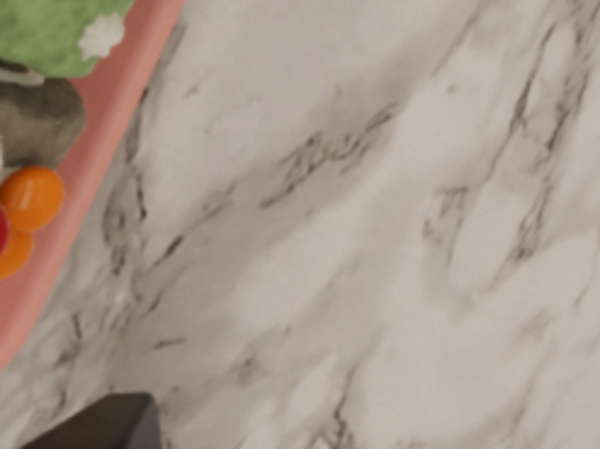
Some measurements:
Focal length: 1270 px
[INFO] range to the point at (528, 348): 16.7 inches
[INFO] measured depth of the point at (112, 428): 3.8 inches
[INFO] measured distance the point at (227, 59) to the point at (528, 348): 7.7 inches
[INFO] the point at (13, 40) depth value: 7.3 inches
